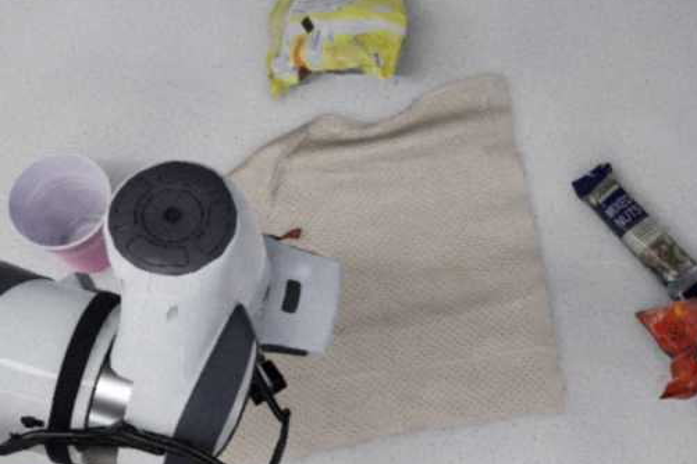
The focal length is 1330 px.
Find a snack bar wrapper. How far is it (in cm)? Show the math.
Pixel: (662, 250)
Edges: (627, 247), (655, 221)
Apparent span = sqrt((655 - 627)^2 + (247 - 221)^2) = 38 px
True span: about 3.5 cm
Distance from the camera = focal length * true span / apparent span = 1330 * 3.5 / 38 = 122.5 cm
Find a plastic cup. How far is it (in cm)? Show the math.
Pixel: (45, 191)
Edges: (57, 258), (60, 151)
Apparent span = sqrt((60 - 57)^2 + (258 - 151)^2) = 107 px
True span: about 9.5 cm
Distance from the camera = focal length * true span / apparent span = 1330 * 9.5 / 107 = 118.1 cm
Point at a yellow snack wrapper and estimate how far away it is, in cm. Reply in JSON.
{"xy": [349, 21], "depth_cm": 126.4}
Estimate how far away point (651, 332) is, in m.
1.228
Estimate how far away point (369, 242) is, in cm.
126.4
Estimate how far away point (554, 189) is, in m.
1.285
